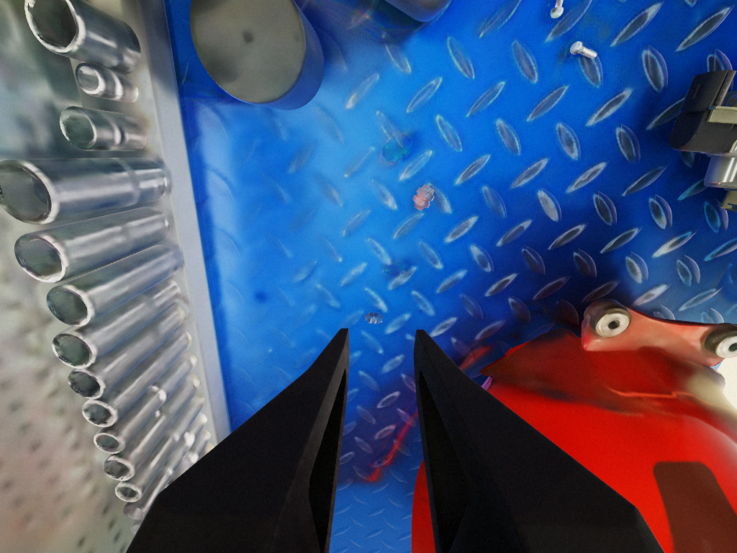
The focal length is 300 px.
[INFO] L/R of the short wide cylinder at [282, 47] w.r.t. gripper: left
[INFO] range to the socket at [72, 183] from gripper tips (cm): 15.7
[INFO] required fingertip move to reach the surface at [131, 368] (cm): left: 15.2; down: 6.2; forward: 3.8
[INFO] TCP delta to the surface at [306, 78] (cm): left: 4.3; up: 8.9; forward: 11.7
